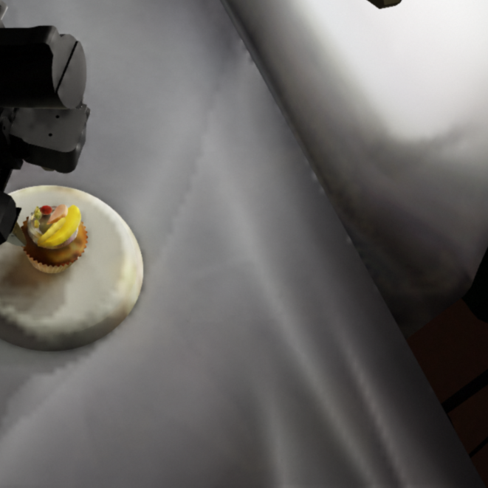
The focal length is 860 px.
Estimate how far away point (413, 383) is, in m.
0.935
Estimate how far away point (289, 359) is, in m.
0.922
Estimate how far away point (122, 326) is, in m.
0.905
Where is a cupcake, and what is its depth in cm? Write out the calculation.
Location: (43, 246)
Endpoints: (54, 205), (54, 273)
Span in the image = 273 - 205 = 68 px
Real span: about 6.9 cm
Depth = focal length * real span / span in the image = 860 * 6.9 / 68 = 87.3 cm
